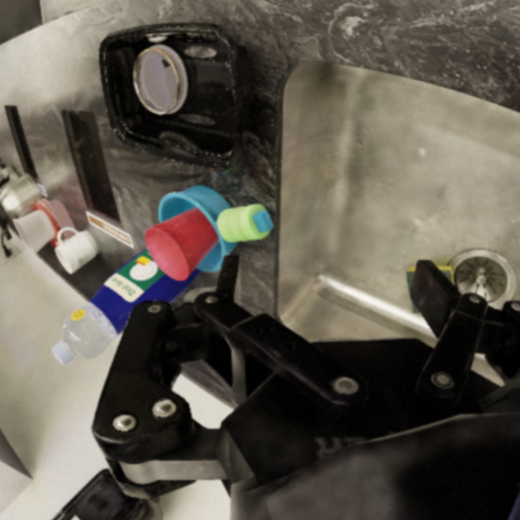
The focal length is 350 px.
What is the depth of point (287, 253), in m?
0.49
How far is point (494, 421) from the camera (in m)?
0.04
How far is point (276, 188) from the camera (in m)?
0.38
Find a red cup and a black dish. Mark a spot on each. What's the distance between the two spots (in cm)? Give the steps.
Red cup: pixel (165, 240), depth: about 44.9 cm
Black dish: pixel (185, 144), depth: about 36.9 cm
Difference across the image: about 11.2 cm
Depth difference = 44.9 - 36.9 = 8.0 cm
Distance = sqrt(difference across the image^2 + depth difference^2) = sqrt(11.2^2 + 8.0^2) = 13.8 cm
